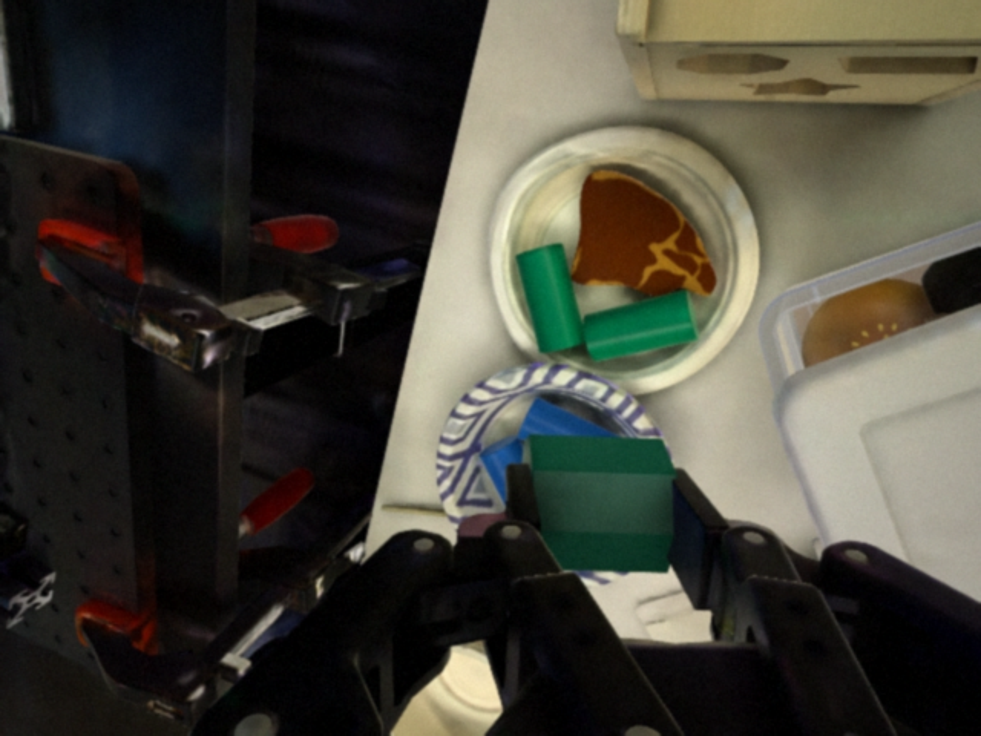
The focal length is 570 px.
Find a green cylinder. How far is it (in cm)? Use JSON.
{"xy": [626, 339], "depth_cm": 32.3}
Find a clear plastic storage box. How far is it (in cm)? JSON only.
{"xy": [779, 356], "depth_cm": 22.1}
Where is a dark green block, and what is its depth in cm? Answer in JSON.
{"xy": [607, 499], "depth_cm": 15.3}
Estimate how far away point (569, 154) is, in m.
0.316
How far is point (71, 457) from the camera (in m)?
0.298
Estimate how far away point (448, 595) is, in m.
0.113
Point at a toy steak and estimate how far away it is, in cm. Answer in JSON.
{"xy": [659, 262], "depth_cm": 31.9}
